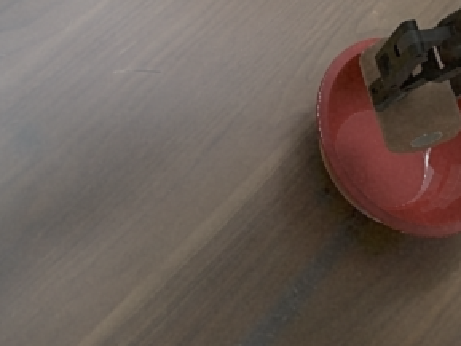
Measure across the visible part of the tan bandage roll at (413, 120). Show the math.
True size ≈ 5.8 cm
Opposite edges: (382, 133), (457, 103)
Size in pixels = √((457 − 382)² + (133 − 103)²) = 81 px
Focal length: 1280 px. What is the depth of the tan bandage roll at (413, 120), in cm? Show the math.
Distance from the camera = focal length × true size ÷ size in pixels = 1280 × 5.8 ÷ 81 = 91.7 cm
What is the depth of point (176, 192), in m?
0.932
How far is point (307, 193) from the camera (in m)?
0.983
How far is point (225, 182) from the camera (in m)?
0.955
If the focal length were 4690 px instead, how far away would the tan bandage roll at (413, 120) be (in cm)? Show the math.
Distance from the camera = focal length × true size ÷ size in pixels = 4690 × 5.8 ÷ 81 = 335.8 cm
